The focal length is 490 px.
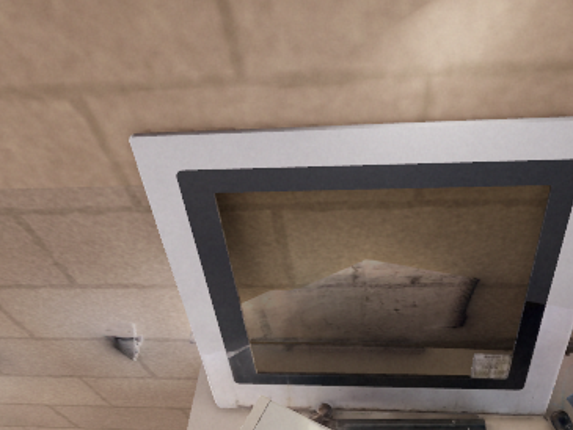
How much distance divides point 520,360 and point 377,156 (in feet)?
1.430

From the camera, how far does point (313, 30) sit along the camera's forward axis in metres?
0.514

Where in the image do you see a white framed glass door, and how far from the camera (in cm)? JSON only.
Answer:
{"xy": [408, 322], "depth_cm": 75.1}

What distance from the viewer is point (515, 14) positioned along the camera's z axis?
0.475 m

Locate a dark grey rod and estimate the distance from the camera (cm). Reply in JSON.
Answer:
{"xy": [324, 419], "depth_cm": 86.6}

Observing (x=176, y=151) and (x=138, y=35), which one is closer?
(x=138, y=35)

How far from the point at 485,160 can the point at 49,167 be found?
0.580 meters

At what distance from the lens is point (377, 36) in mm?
510

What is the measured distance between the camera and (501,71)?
519 millimetres

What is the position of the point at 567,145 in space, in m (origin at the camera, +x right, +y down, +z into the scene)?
(0.329, -0.082, 0.558)

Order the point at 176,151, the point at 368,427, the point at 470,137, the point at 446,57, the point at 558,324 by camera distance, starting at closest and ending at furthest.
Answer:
1. the point at 446,57
2. the point at 470,137
3. the point at 176,151
4. the point at 558,324
5. the point at 368,427

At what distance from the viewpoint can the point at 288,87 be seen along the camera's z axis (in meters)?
0.567

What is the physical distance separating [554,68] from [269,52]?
0.302 metres

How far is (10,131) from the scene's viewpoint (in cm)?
66.7

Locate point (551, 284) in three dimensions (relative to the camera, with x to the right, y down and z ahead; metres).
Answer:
(0.378, 0.099, 0.670)

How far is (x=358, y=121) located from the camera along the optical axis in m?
0.590

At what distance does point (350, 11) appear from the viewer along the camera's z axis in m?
0.494

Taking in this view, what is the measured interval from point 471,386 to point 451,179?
0.413 m

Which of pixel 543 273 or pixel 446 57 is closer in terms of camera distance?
pixel 446 57
